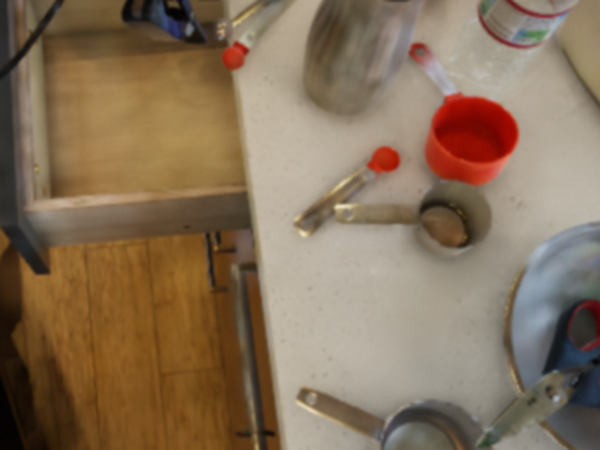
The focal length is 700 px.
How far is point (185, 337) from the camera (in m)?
1.513
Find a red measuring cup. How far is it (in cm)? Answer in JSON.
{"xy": [465, 145], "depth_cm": 62.3}
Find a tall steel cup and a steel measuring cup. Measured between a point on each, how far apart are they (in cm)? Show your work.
Tall steel cup: pixel (344, 22), depth: about 52.5 cm
Steel measuring cup: pixel (441, 438), depth: about 56.6 cm
Difference across the image: about 33.1 cm
Depth difference = 56.6 - 52.5 = 4.1 cm
Distance = sqrt(difference across the image^2 + depth difference^2) = sqrt(33.1^2 + 4.1^2) = 33.4 cm
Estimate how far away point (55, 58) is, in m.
0.810
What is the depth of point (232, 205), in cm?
71.3
